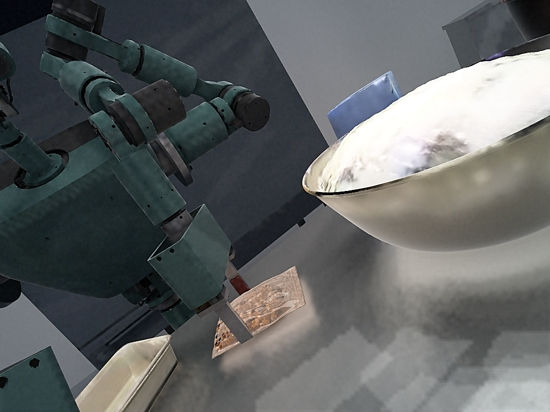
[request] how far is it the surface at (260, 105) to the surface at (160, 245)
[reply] Roughly 41.1 cm
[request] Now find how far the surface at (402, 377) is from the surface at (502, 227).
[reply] Roughly 14.2 cm
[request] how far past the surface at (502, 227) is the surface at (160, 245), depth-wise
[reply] Roughly 11.6 cm
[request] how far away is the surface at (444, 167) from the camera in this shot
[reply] Roughly 21.2 cm
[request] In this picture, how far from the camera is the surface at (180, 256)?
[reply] Roughly 32.1 cm
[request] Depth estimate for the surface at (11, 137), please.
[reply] Roughly 45.5 cm
